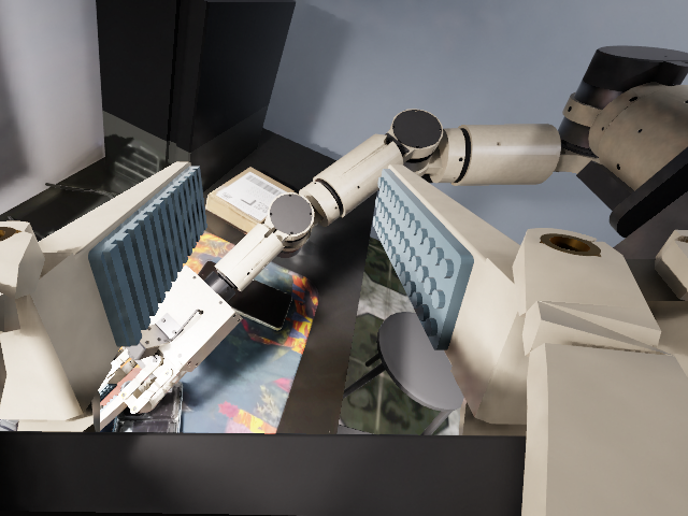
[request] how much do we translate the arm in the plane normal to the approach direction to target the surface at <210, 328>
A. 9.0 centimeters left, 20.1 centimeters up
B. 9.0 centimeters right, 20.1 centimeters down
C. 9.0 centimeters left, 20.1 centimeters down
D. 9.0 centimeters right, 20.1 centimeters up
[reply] C
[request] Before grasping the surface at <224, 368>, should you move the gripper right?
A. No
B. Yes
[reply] A
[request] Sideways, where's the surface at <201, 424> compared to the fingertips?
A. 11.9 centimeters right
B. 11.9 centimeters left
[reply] B
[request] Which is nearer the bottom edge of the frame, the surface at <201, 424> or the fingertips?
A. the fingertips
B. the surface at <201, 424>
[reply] B
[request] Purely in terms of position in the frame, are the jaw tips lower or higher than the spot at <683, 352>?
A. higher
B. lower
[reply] A
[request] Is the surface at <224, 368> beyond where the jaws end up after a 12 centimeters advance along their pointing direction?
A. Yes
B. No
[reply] A
